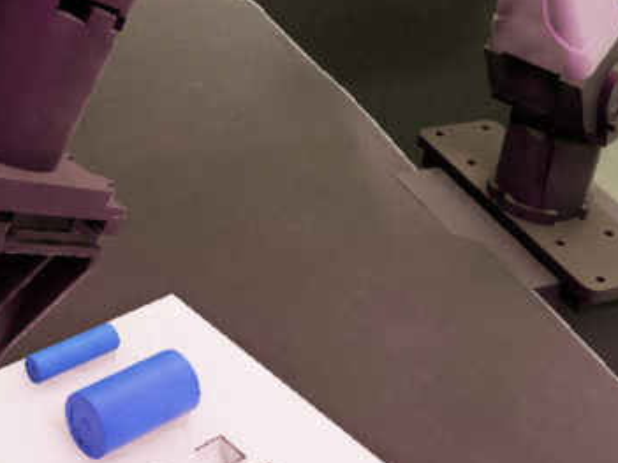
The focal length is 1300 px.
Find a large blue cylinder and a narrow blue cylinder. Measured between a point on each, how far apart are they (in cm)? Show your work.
Large blue cylinder: at (161, 377), depth ≈ 62.2 cm
Narrow blue cylinder: at (53, 358), depth ≈ 65.1 cm
Gap across the image ≈ 5.6 cm
Depth gap = 65.1 - 62.2 = 2.9 cm
Total distance = √(gap across the image² + depth gap²) = √(5.6² + 2.9²) = 6.3 cm
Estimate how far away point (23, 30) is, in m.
0.38
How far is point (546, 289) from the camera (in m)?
0.81
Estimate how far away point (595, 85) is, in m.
0.77
